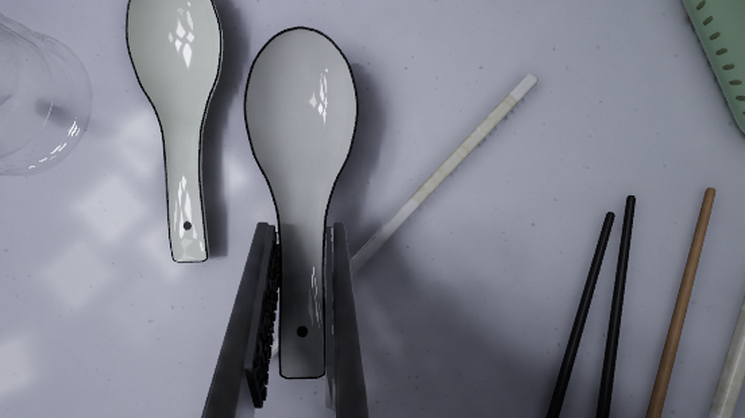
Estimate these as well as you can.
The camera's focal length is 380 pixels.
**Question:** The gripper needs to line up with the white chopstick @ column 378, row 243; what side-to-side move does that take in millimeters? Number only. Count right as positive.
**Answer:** 32

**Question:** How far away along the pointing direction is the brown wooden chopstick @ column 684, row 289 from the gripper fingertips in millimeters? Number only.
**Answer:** 6

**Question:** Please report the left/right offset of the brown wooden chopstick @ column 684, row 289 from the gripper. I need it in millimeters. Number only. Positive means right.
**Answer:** 165

